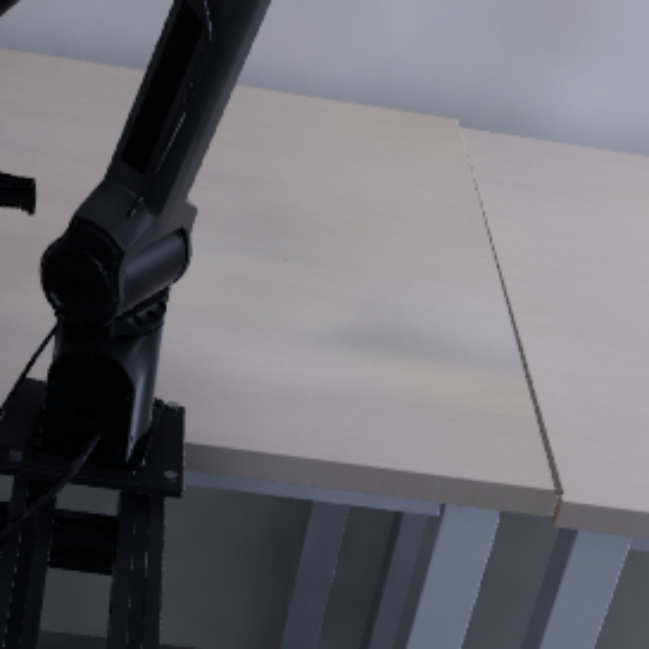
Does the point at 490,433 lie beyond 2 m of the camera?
no
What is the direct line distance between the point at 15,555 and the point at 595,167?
around 0.99 m
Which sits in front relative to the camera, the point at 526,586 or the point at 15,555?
the point at 15,555
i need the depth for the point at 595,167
around 1.95 m
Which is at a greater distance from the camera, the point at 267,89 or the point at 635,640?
the point at 635,640
